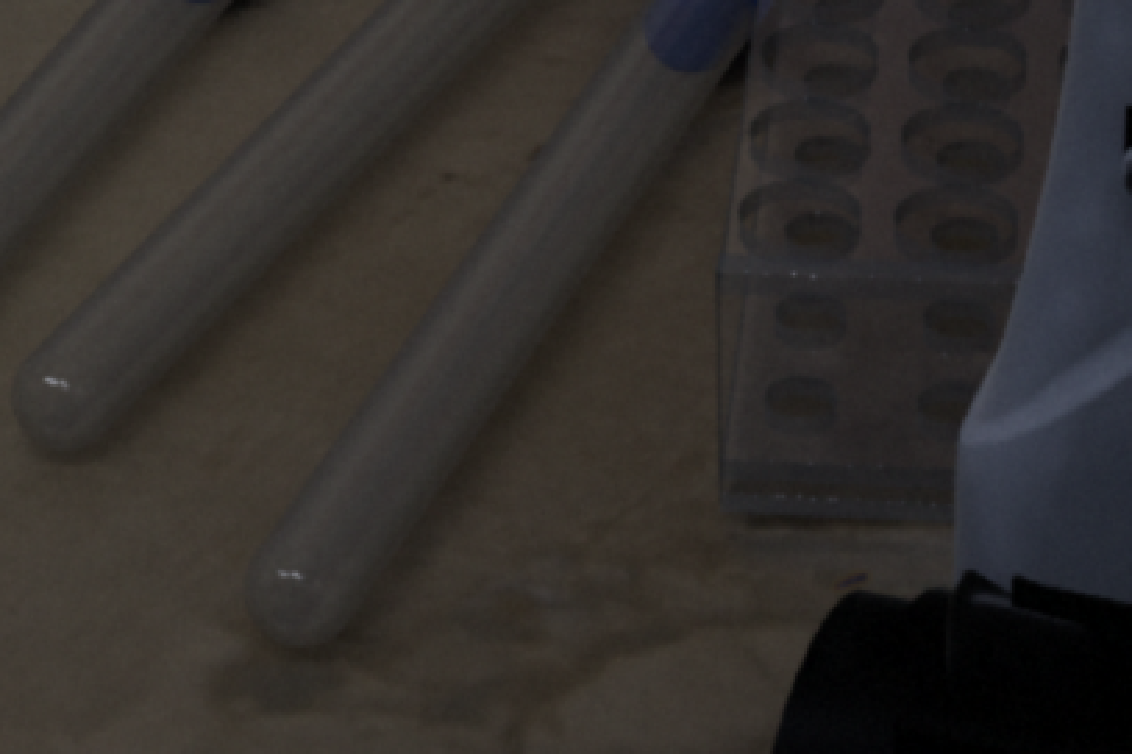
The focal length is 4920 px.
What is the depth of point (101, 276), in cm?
67.2
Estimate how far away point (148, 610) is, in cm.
60.9
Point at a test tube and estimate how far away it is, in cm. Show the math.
Position in the image: (346, 493)
Opposite edges: (453, 273), (544, 335)
Apparent size = √((544 − 453)² + (335 − 273)²) = 110 px
Actual size ≈ 1.4 cm
Distance = focal length × actual size / apparent size = 4920 × 1.4 / 110 = 62.6 cm
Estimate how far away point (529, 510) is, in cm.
62.0
